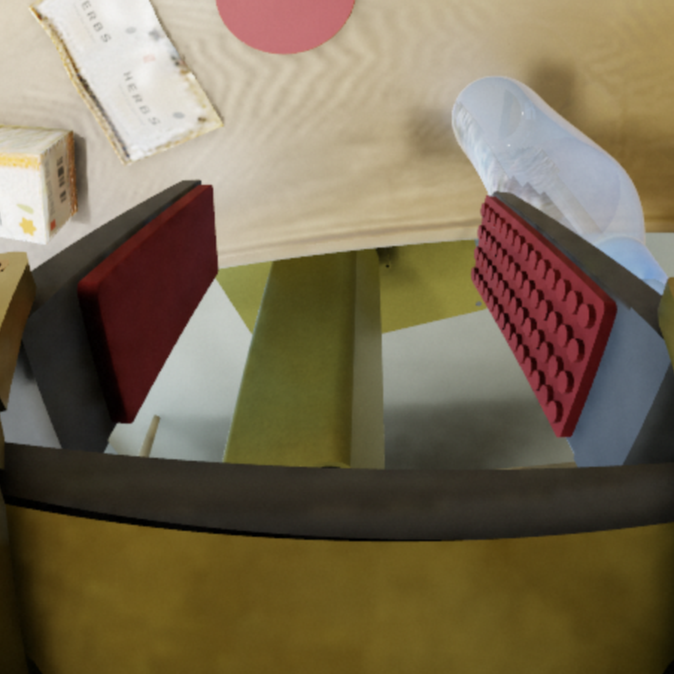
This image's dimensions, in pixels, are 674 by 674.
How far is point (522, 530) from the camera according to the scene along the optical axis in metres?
0.023

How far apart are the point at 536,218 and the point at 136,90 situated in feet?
1.003

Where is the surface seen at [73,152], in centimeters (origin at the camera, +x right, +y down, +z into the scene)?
(-20.7, -15.0, 32.0)

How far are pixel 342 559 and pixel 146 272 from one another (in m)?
0.057

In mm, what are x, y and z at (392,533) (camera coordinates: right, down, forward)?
(3, 10, 23)

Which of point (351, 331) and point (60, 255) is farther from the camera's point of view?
point (351, 331)

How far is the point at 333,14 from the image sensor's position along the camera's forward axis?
25.4 cm

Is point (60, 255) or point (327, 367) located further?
point (327, 367)

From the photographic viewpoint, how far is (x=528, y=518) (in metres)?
0.024

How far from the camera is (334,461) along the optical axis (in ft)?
1.353

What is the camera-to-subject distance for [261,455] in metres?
0.447

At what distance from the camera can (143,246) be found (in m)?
0.064

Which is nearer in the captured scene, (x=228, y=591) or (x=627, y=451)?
(x=228, y=591)

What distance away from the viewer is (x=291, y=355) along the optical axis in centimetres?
54.1

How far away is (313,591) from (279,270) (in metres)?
0.691

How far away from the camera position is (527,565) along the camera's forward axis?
20mm

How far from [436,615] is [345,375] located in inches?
18.72
